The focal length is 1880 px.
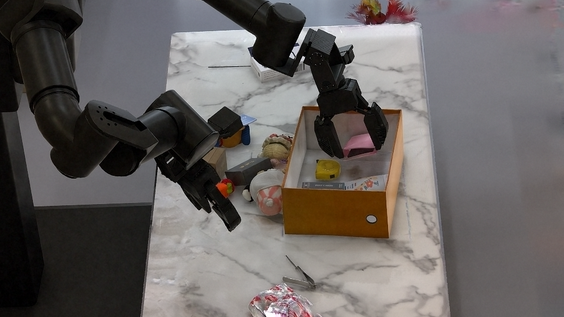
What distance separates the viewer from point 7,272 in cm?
380.9

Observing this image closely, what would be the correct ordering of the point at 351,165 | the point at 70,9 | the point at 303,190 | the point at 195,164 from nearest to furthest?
the point at 70,9
the point at 195,164
the point at 303,190
the point at 351,165

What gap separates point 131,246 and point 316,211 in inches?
18.82

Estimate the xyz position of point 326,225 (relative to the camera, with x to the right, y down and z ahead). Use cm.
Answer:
(8.9, 13.5, 375.6)

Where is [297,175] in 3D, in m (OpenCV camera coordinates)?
(0.031, 0.035, 3.900)

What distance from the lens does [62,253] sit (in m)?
3.997

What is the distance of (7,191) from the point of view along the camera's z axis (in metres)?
3.688

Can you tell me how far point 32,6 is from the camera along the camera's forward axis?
321.2cm

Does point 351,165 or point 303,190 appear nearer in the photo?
point 303,190

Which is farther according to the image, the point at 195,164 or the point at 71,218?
the point at 71,218

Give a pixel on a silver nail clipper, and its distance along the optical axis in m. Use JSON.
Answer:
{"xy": [308, 285], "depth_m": 3.638}

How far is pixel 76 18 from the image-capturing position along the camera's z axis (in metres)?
3.211

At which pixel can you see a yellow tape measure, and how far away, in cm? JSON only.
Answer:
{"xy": [331, 167], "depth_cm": 392.1}

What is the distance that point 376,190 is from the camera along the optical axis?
368.8cm

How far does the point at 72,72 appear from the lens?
10.342 feet

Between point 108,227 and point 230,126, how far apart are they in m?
0.705

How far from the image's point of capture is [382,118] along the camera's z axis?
382.6 centimetres

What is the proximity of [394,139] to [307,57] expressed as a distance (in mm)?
324

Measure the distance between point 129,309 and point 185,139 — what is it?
2.214ft
